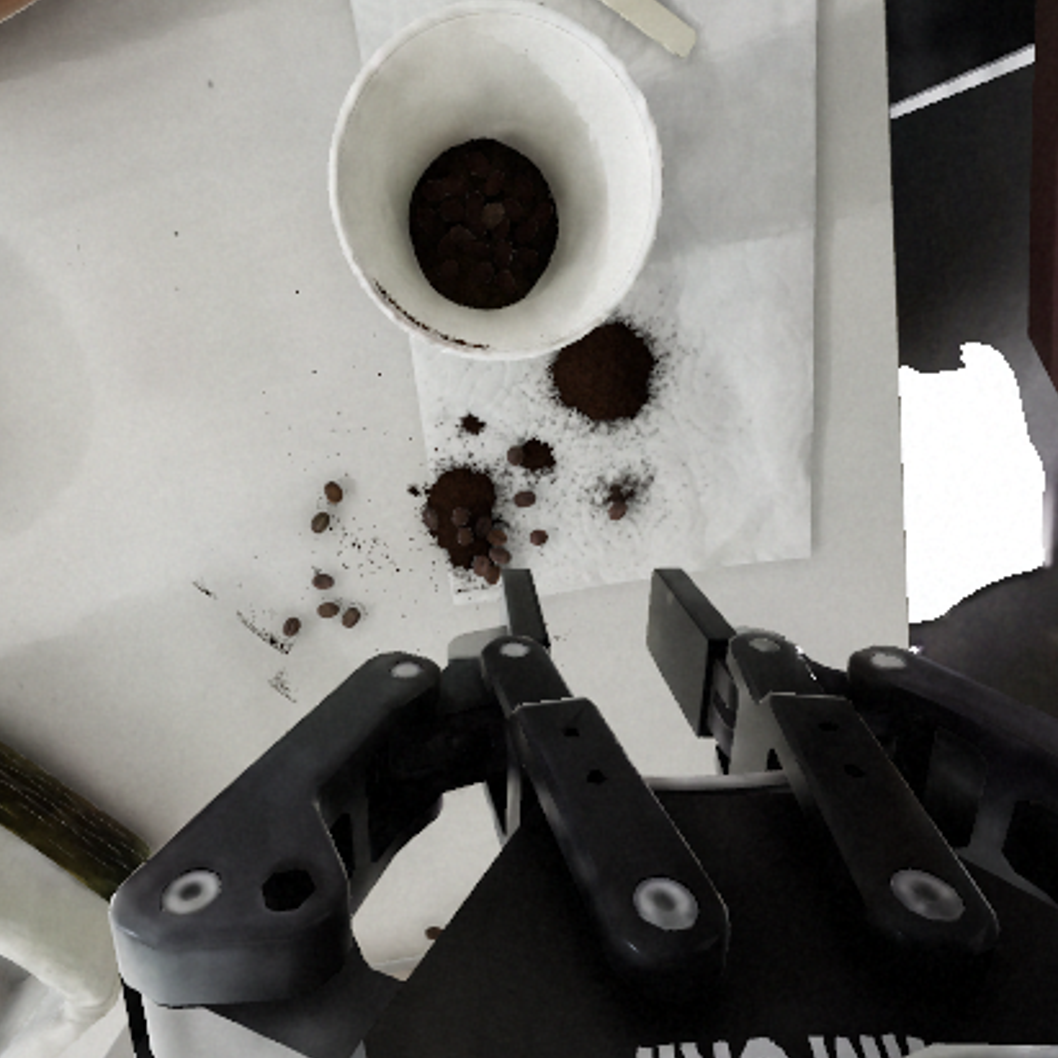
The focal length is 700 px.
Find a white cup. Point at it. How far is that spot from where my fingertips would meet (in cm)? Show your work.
Where the fingertips would meet: at (588, 608), depth ≈ 16.9 cm
White cup: at (382, 150), depth ≈ 21.8 cm
Ahead = object depth - fingertip depth = 21.8 - 16.9 = 4.9 cm
Right of the fingertips ≈ -5.6 cm
Down from the fingertips ≈ -13.4 cm
Distance = √(ahead² + right² + down²) = √(4.9² + (-5.6)² + (-13.4)²) = 15.3 cm
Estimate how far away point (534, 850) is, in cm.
8.3
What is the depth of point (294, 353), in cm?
31.0
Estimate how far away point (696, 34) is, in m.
0.28
